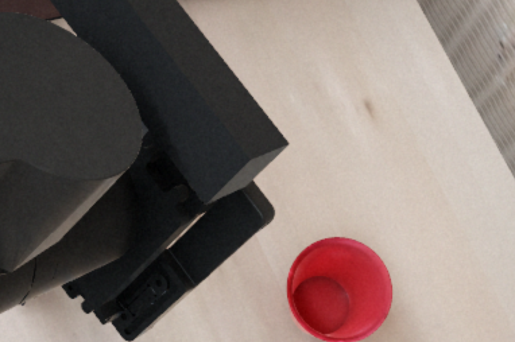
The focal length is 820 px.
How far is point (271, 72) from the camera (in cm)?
71.7
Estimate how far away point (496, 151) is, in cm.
72.3
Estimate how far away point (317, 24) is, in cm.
73.4
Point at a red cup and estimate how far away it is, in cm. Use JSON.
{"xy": [336, 283], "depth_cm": 67.2}
